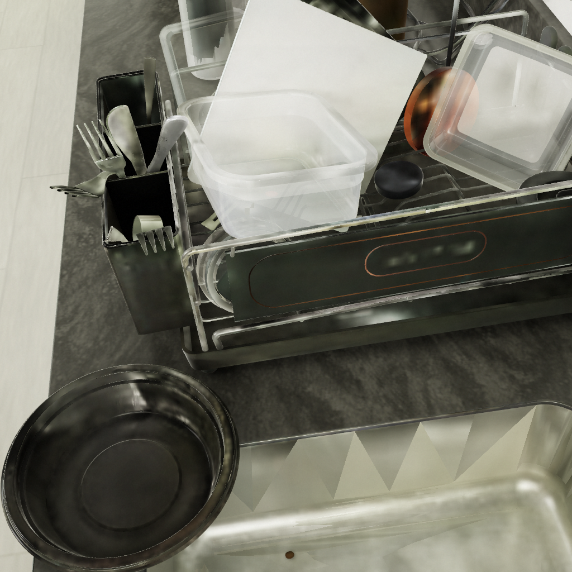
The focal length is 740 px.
What's the depth to the fork located at 113,165?
about 613 millimeters

Can you tell how far the round black dish located at 126,489 is from the camera?
about 608 millimeters

Would you say the point at 214,455 lies more than 800 millimeters from where the camera is? Return a boolean.
false

